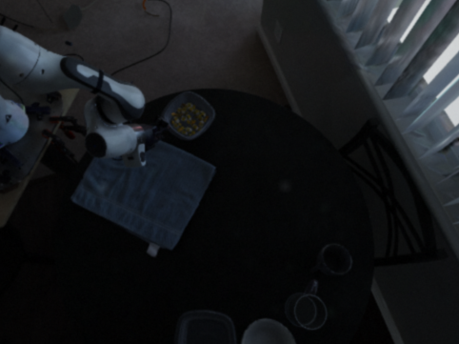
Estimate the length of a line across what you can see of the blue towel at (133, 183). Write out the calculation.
Real size ~ 42.2 cm
Opposite edges: (92, 160), (192, 216)
Size in the image = sqrt((192 - 92)**2 + (216 - 160)**2) = 115 px
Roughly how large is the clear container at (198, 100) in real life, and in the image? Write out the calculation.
Real size ~ 17.8 cm
Opposite edges: (171, 132), (205, 99)
Size in the image = sqrt((205 - 171)**2 + (132 - 99)**2) = 47 px
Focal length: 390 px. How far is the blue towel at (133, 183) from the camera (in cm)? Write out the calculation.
Depth = focal length * real size / size in the image = 390 * 42.2 / 115 = 143.1 cm
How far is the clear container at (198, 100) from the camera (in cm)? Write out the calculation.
Depth = focal length * real size / size in the image = 390 * 17.8 / 47 = 147.7 cm
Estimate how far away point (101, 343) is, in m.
1.22
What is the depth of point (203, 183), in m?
1.40
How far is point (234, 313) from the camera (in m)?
1.23
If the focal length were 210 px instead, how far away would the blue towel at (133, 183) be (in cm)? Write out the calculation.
Depth = focal length * real size / size in the image = 210 * 42.2 / 115 = 77.1 cm
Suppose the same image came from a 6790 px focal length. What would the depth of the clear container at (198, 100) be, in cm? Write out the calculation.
Depth = focal length * real size / size in the image = 6790 * 17.8 / 47 = 2571.5 cm
